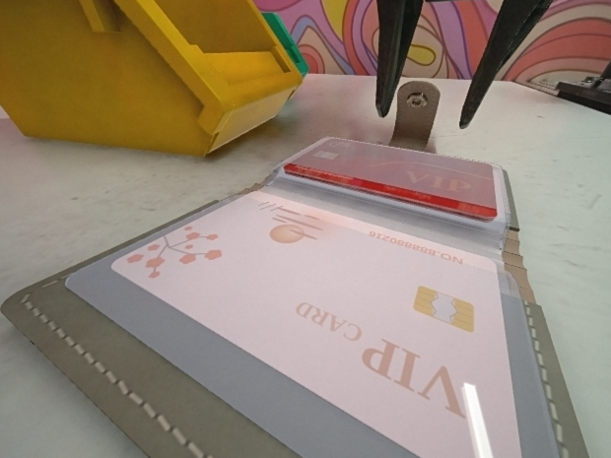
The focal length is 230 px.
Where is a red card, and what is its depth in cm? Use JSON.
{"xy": [395, 192], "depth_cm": 8.9}
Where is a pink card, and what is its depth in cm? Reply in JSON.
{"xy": [437, 250], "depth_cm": 6.7}
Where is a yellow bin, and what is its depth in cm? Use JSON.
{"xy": [217, 65], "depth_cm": 11.9}
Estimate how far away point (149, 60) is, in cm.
10.9
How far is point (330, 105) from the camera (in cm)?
26.4
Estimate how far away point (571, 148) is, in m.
0.159
